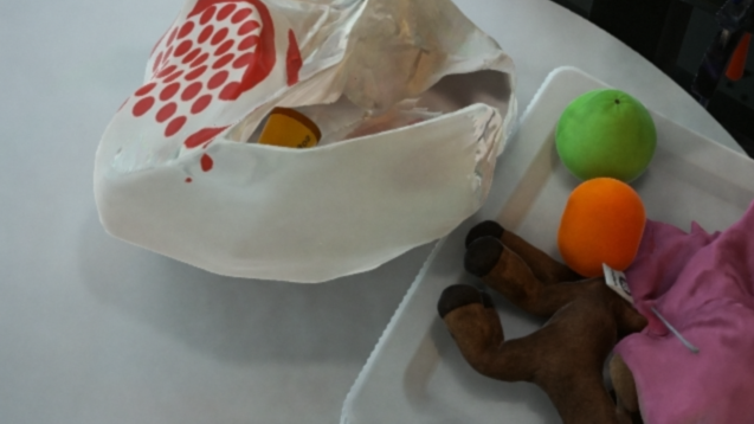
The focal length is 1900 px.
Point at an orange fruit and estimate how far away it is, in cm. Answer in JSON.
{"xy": [605, 212], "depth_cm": 138.1}
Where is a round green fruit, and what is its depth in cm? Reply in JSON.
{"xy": [624, 141], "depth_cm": 142.9}
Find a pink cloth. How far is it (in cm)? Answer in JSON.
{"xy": [729, 309], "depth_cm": 134.3}
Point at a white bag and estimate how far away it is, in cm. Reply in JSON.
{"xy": [400, 182], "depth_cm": 132.7}
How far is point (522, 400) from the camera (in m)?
1.383
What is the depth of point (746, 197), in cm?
147.9
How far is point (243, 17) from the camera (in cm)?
148.4
